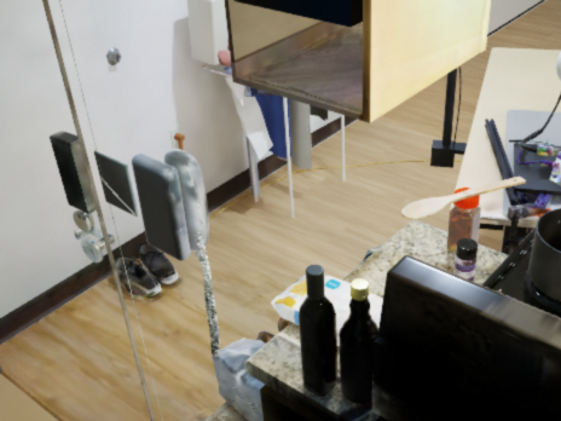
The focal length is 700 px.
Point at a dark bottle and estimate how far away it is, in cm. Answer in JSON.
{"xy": [317, 327], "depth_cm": 116.7}
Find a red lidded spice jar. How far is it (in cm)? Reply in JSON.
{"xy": [468, 226], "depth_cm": 153.5}
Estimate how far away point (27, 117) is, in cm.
241.3
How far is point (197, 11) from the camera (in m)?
2.680
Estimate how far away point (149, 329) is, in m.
2.683
